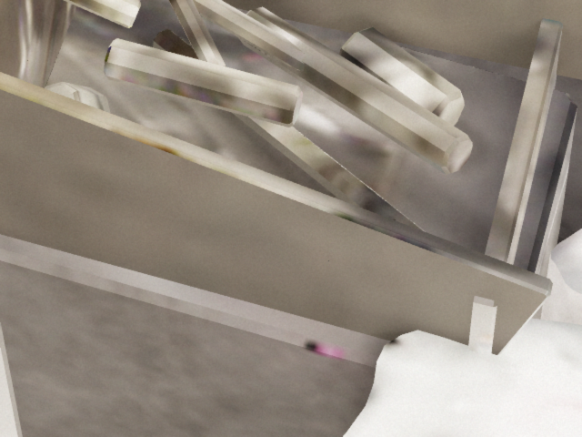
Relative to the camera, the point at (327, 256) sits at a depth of 54 centimetres.
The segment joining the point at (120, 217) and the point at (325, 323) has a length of 6 centimetres.
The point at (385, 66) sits 59 centimetres from the camera.
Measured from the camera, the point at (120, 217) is 55 centimetres away.
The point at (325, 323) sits 56 centimetres from the camera.
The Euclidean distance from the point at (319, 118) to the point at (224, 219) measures 7 centimetres.
